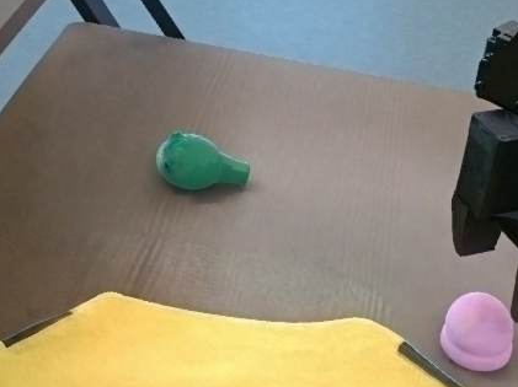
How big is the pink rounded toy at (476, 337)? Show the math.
Physical span ≈ 4.6 cm
Edges: (476, 292), (476, 371)
Apparent span = 371 - 292 = 79 px
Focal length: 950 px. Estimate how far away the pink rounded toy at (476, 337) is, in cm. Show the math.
Depth = focal length * physical span / apparent span = 950 * 4.6 / 79 = 55.3 cm
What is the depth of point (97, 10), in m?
0.824
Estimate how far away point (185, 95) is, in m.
0.749
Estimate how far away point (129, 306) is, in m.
0.540
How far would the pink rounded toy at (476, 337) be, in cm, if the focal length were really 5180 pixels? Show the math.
Depth = focal length * physical span / apparent span = 5180 * 4.6 / 79 = 301.6 cm
